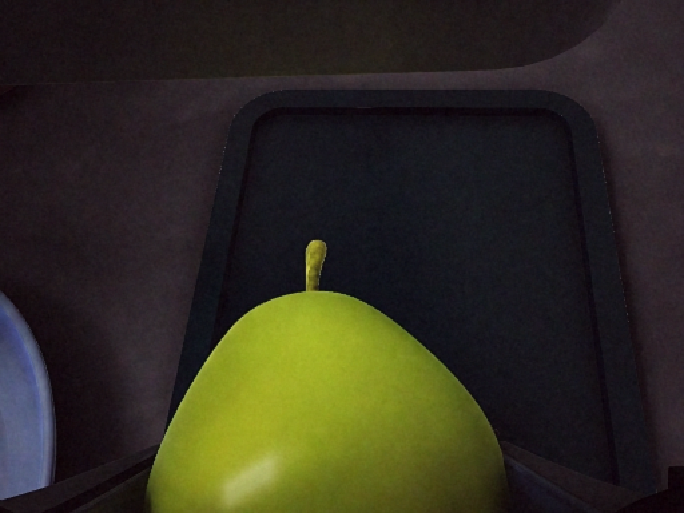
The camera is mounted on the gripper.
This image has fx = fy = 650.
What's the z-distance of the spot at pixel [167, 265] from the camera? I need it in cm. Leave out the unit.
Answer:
26.9
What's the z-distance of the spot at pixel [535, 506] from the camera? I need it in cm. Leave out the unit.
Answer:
11.5
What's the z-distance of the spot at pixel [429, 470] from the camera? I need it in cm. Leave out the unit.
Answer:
11.1
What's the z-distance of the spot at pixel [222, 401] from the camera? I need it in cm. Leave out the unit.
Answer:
12.0
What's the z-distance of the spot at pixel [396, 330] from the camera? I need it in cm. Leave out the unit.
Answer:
13.6
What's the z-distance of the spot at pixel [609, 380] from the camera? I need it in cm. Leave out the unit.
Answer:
22.1
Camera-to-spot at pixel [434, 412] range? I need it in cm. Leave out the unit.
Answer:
11.7
